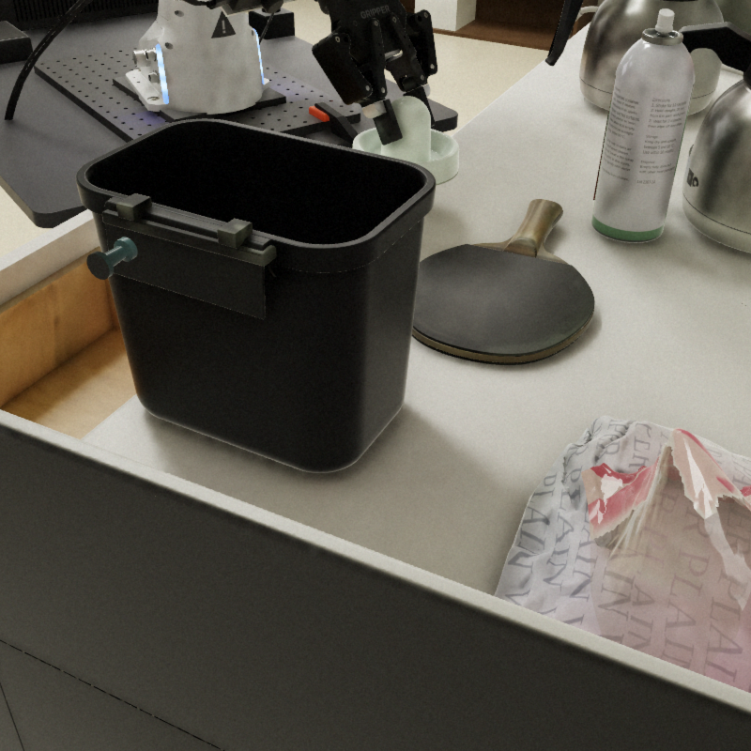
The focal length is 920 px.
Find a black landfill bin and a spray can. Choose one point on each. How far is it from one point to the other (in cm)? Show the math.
Black landfill bin: pixel (271, 287), depth ≈ 49.0 cm
Spray can: pixel (646, 194), depth ≈ 80.5 cm
Difference in the image plane ≈ 30.8 cm
Depth difference = 80.5 - 49.0 = 31.5 cm
Straight-line distance = √(difference in the image plane² + depth difference²) = √(30.8² + 31.5²) = 44.1 cm
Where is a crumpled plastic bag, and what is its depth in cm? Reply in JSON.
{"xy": [712, 543], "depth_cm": 37.6}
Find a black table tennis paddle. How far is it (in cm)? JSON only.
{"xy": [483, 287], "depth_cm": 73.7}
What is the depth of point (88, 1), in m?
1.10
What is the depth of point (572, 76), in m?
1.23
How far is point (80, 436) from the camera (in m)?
0.85
